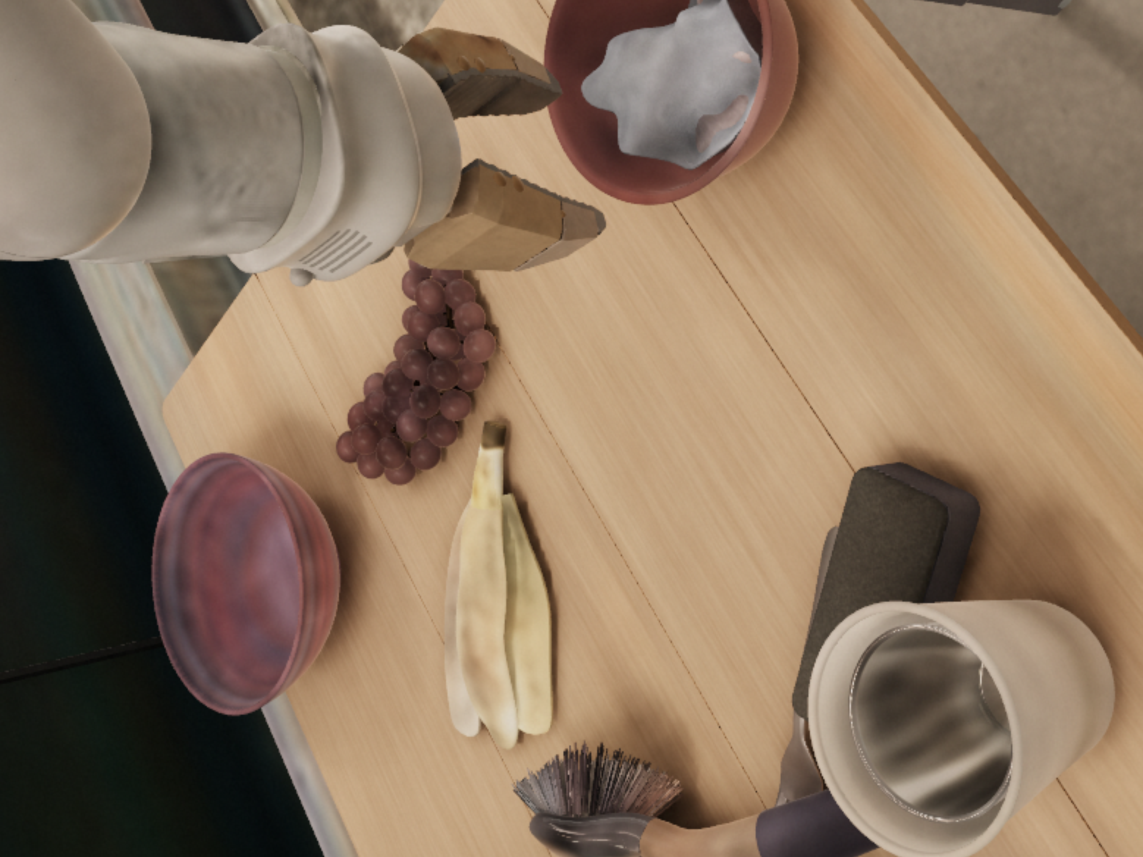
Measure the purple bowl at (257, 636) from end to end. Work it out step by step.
Real size ≈ 15.1 cm
Endpoints: (246, 457), (246, 712)
Apparent size = 712 - 457 = 255 px
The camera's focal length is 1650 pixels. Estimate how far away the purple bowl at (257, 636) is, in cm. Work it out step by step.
Distance from the camera = focal length × real size / apparent size = 1650 × 15.1 / 255 = 97.7 cm
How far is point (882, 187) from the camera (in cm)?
76.3
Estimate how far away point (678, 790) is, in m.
0.806
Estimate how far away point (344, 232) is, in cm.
60.9
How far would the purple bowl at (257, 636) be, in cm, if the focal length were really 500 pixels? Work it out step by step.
Distance from the camera = focal length × real size / apparent size = 500 × 15.1 / 255 = 29.6 cm
